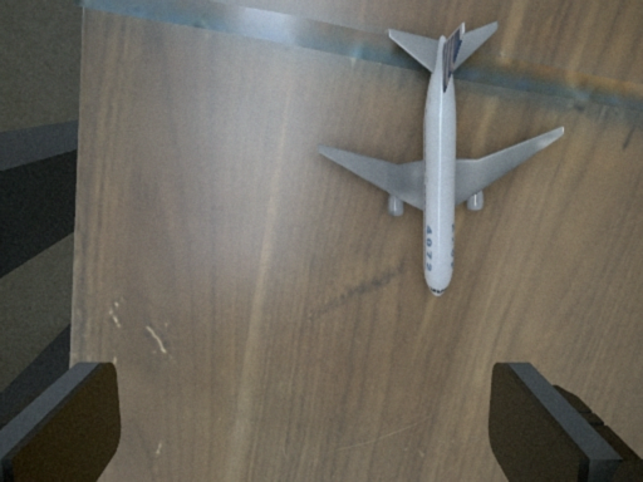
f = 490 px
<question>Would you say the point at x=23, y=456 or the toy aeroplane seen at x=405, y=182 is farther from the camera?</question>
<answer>the toy aeroplane seen at x=405, y=182</answer>
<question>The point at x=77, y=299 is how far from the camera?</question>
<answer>~29.5 centimetres</answer>
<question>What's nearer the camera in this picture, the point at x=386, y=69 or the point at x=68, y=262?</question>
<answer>the point at x=386, y=69</answer>
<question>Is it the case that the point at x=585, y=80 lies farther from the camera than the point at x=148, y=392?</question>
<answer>no</answer>
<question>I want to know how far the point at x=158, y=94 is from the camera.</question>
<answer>~26.0 centimetres</answer>
